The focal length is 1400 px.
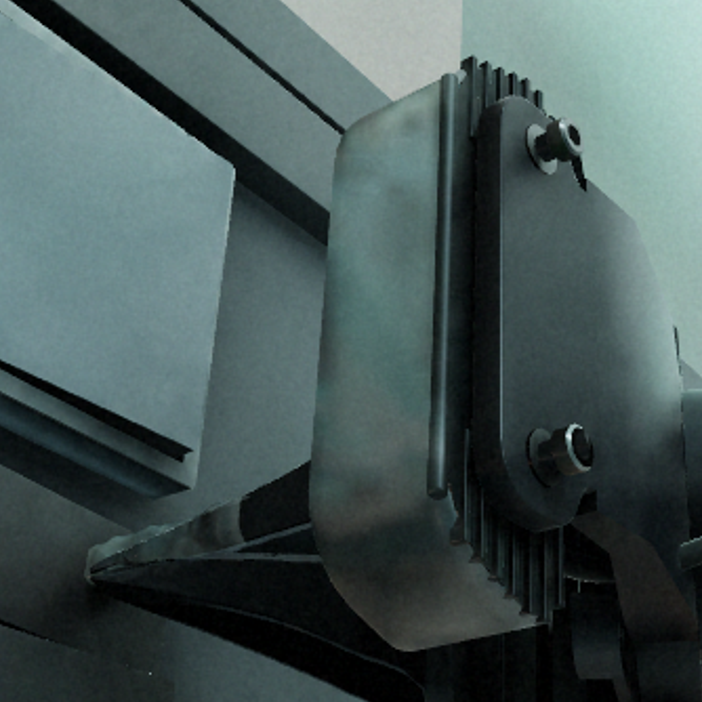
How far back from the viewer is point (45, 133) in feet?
0.956

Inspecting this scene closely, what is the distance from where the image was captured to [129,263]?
0.298 metres

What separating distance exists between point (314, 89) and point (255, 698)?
163 millimetres

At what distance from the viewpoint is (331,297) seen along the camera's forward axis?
18.1cm

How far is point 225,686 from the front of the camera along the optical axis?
0.308m

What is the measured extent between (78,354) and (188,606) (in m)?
0.054

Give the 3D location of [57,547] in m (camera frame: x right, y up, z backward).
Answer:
(-0.056, -0.037, -0.269)

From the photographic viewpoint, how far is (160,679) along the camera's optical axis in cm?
27.6

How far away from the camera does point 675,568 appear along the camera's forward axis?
193mm

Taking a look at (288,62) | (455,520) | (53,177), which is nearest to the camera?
(455,520)

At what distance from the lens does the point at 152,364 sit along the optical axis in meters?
0.294

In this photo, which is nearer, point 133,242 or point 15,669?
point 15,669

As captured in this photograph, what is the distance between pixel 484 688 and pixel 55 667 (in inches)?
3.18

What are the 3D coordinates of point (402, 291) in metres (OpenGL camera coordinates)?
(0.006, 0.007, -0.172)

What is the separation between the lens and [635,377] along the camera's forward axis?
0.617 feet

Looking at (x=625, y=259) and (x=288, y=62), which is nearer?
(x=625, y=259)

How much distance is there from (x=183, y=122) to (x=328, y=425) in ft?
0.613
